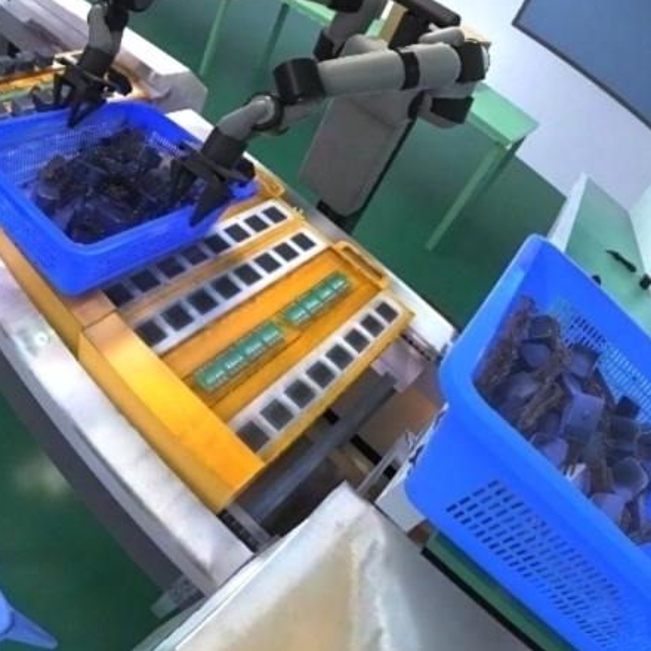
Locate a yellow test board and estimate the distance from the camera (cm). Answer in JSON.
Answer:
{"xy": [219, 389], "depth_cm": 75.1}

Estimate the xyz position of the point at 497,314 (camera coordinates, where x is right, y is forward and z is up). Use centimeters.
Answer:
(13.1, 38.3, 0.8)

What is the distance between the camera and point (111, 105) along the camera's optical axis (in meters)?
0.848

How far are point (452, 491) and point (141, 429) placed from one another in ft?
1.568

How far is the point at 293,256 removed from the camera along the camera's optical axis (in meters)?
0.986

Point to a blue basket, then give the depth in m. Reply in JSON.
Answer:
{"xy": [33, 210], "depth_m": 0.570}

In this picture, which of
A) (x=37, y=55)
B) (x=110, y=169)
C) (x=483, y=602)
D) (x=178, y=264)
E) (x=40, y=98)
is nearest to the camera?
(x=483, y=602)

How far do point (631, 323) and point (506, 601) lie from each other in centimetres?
40.8

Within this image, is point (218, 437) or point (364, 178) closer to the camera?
point (218, 437)

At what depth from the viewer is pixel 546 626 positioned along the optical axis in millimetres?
357

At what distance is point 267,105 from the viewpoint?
643 mm

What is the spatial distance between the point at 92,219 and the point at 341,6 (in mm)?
686

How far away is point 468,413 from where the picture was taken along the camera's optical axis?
0.284 meters

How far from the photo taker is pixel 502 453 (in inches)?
11.01

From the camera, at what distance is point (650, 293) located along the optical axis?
1447 mm

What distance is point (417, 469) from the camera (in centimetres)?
37.0

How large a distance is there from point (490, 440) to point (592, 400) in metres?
0.224

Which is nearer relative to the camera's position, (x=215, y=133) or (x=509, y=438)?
(x=509, y=438)

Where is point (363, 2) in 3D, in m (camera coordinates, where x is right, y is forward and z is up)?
(0.093, 0.948, 0.674)
